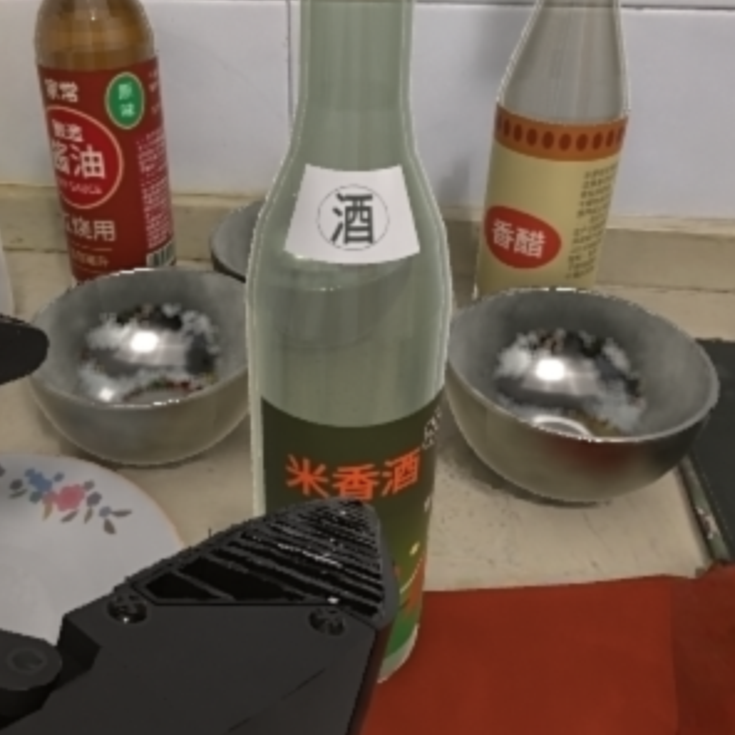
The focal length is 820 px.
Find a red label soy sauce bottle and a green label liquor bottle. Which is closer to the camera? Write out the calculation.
Red label soy sauce bottle: pixel (100, 58), depth ~ 39.0 cm
Green label liquor bottle: pixel (371, 209), depth ~ 19.0 cm
Depths: 19.0 < 39.0
Closer: green label liquor bottle
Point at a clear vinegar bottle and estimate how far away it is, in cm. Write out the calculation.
Position in the image: (582, 68)
Edges: (507, 71), (627, 86)
Span in the image = sqrt((627 - 507)**2 + (86 - 71)**2) = 121 px
Real span ~ 5.5 cm
Depth = focal length * real span / span in the image = 820 * 5.5 / 121 = 37.3 cm
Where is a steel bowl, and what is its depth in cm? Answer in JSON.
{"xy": [629, 391], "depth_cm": 38.3}
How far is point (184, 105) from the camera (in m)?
0.497
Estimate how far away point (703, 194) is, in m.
0.484
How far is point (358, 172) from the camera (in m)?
0.189
